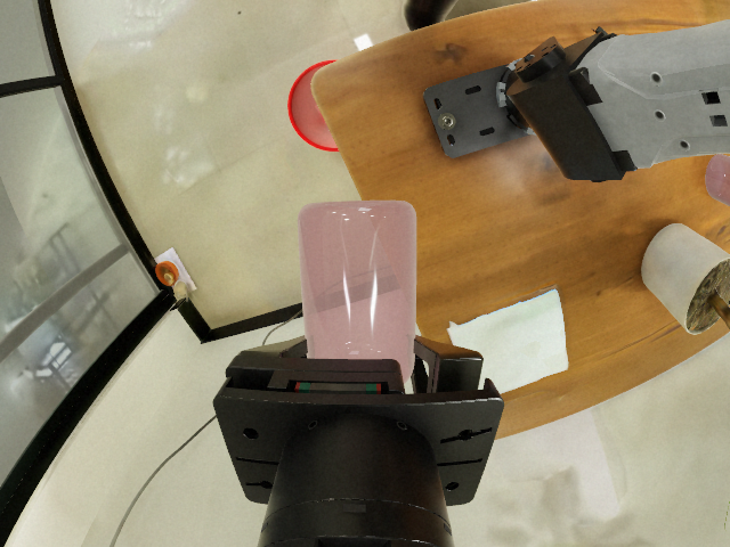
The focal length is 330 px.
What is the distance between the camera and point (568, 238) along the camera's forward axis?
319 mm

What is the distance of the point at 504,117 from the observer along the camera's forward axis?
10.05 inches

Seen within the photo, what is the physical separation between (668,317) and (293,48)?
1.14m

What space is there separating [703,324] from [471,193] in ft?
1.13

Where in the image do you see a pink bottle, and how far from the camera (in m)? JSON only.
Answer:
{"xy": [357, 250], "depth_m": 0.147}

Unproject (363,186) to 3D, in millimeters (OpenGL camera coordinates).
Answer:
(-2, 86, -316)

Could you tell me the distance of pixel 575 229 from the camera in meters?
0.31

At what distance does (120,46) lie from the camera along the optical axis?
80.9 cm

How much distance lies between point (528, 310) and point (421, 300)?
0.14 meters

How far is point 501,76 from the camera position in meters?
0.24

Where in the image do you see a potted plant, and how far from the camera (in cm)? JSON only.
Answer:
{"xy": [691, 285], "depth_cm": 22.4}

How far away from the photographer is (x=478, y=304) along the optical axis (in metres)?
0.37

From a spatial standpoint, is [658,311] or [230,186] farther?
[230,186]

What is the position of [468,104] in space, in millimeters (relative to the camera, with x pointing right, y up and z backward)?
(92, 150, -254)

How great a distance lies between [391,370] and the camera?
114 millimetres

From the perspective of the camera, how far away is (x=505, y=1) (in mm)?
684

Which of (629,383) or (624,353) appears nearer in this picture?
(624,353)

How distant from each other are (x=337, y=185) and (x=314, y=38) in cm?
49.4
